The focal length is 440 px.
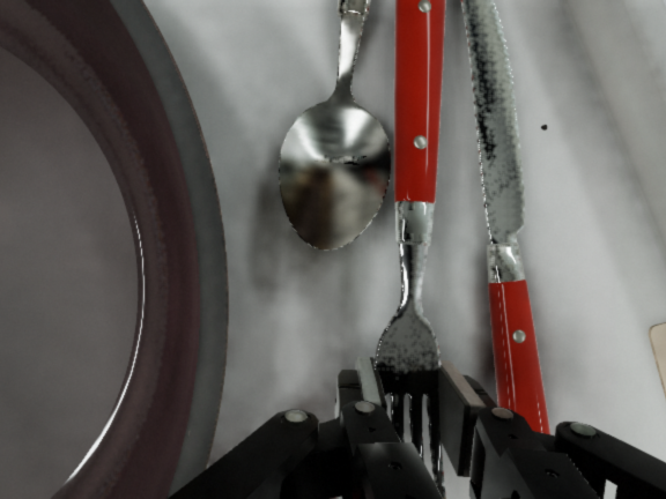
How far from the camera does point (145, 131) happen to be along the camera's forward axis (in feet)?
0.52

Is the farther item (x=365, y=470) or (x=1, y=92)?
(x=1, y=92)

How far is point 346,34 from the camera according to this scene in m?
0.17

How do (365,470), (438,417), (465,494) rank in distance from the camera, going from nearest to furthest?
1. (365,470)
2. (438,417)
3. (465,494)

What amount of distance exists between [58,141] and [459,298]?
168 millimetres

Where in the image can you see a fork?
[397,357]

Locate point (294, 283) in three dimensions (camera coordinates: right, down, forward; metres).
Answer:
(-0.015, 0.013, 0.173)

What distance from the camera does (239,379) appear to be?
0.563ft

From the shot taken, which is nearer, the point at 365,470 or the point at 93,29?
the point at 365,470

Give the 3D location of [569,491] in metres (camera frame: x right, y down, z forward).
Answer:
(0.044, 0.045, 0.083)

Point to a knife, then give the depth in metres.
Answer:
[490, 79], 0.172 metres

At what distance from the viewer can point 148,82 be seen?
12.6cm

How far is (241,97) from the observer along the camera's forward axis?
173 mm

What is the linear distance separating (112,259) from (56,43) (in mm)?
84

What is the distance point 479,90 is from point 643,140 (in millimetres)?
63

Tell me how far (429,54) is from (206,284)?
111 millimetres

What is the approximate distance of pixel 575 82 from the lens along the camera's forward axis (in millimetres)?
177

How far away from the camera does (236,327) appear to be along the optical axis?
172 millimetres

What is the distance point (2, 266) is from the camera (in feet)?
0.54
